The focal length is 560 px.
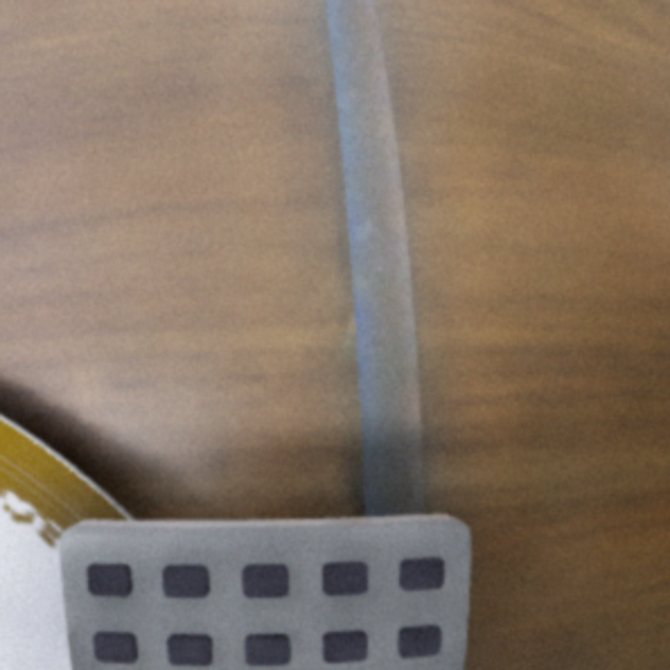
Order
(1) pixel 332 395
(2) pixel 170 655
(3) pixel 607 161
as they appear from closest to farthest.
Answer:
(2) pixel 170 655 < (1) pixel 332 395 < (3) pixel 607 161

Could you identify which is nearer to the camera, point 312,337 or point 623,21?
point 312,337

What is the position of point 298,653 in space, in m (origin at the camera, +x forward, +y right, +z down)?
(0.067, -0.004, 0.043)

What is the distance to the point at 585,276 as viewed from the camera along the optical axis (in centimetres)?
14.1

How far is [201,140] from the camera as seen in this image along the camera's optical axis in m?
0.133

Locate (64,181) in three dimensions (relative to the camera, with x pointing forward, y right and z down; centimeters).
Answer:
(12.7, -6.7, -4.1)

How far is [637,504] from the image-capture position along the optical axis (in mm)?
134

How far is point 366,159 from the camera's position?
0.451 ft

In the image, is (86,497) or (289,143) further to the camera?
(289,143)

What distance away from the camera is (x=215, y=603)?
67 mm

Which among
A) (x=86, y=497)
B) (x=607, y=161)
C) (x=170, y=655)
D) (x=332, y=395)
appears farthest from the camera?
(x=607, y=161)

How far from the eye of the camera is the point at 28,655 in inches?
4.14

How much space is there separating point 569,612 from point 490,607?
0.025 m

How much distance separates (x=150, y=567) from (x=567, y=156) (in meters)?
0.146

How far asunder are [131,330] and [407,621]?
0.089 meters

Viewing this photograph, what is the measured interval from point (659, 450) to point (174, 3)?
0.609 ft

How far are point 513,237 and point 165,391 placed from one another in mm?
94

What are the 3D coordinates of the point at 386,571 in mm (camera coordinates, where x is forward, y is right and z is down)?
(70, 7, 32)

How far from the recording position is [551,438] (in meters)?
0.133

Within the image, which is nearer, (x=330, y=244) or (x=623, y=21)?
(x=330, y=244)

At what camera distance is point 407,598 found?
0.230 ft

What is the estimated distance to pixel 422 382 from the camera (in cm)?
13.1

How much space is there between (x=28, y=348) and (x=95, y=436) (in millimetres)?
28
